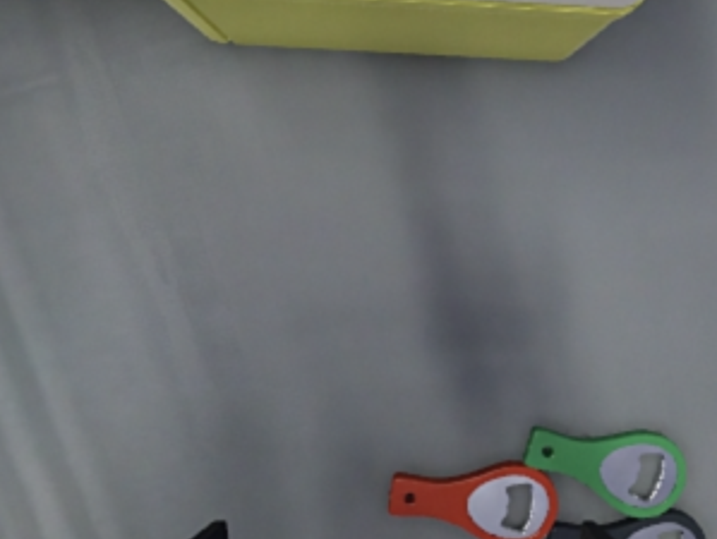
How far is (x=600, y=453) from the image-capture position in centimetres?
23.9

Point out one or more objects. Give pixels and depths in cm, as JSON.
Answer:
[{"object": "green bottle opener", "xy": [583, 458], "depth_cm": 24.0}]

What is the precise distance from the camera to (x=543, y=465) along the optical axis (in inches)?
9.57

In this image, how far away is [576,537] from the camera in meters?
0.248

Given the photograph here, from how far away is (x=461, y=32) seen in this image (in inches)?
7.28
